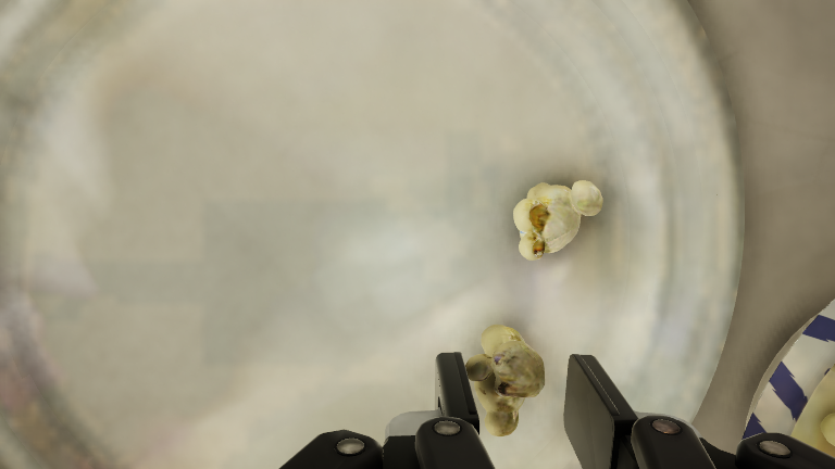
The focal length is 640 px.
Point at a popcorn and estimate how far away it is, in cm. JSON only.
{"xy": [548, 214], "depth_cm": 17.0}
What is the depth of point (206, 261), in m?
0.171
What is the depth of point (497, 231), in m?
0.182
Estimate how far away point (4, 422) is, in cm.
16.0
